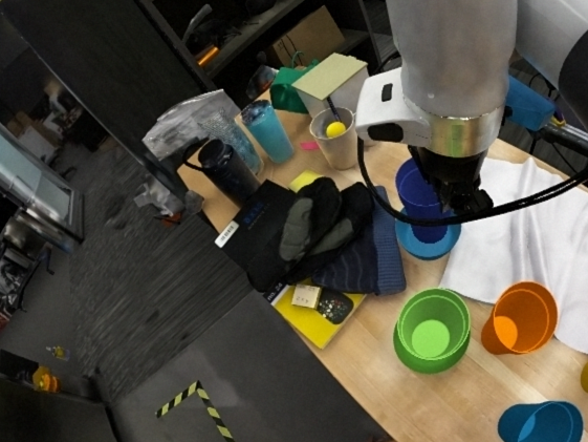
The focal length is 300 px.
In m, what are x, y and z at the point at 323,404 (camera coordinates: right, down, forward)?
(0.148, 0.927, 1.323)

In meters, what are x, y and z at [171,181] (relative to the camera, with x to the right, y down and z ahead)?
(-0.510, -0.159, 1.170)

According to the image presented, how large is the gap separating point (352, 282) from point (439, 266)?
0.526 feet

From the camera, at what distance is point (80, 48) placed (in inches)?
27.53

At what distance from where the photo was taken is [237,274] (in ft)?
6.418

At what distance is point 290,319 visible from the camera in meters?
0.543

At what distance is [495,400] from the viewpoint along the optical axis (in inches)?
13.35

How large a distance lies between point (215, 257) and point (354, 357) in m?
1.768

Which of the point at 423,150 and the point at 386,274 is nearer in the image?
the point at 423,150

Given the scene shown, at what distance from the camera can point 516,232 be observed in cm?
43.3

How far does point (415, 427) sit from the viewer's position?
0.372 meters

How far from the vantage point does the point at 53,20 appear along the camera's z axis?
1.918ft

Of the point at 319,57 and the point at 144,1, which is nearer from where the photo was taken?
the point at 144,1

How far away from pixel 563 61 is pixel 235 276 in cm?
198.1

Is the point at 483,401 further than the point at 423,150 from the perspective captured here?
Yes

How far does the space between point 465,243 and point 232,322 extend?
1587mm

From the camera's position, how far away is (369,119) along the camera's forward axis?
0.231 metres
